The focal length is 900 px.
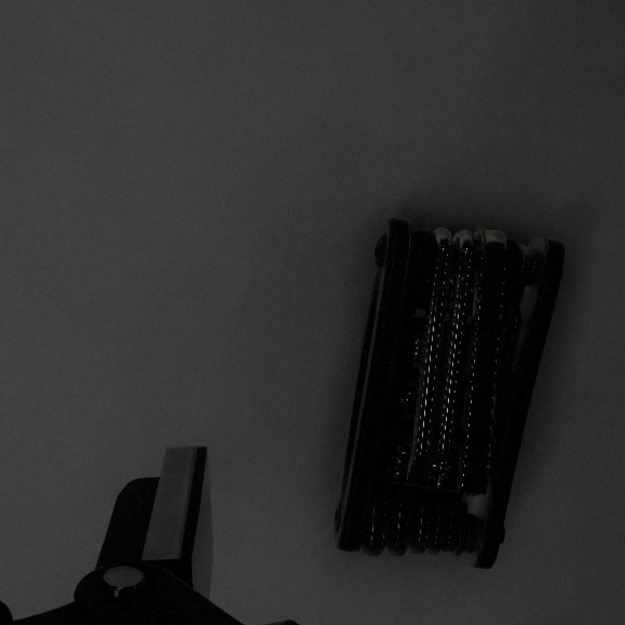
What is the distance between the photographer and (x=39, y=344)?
0.244 metres

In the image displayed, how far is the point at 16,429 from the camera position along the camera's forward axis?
0.823ft

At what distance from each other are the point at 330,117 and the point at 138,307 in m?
0.071

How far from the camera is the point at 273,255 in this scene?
23.9cm

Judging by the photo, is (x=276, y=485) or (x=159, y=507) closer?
(x=159, y=507)

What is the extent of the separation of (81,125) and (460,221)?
0.100 meters

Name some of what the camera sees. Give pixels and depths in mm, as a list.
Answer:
- black multitool (457, 422): 224 mm

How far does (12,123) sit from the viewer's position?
0.228 m

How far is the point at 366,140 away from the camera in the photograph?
0.231 m

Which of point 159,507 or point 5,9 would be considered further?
point 5,9

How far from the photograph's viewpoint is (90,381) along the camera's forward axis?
0.812 feet

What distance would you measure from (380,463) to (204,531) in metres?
0.111

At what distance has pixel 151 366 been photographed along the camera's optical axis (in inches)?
9.71

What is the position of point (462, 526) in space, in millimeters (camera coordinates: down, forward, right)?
(56, 237, 39)

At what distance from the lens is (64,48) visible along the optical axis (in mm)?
223

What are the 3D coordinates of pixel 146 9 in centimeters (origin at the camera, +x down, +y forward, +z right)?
(-7.4, 22.1, -4.0)

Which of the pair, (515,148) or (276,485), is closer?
(515,148)

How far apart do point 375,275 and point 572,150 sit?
5.9 cm
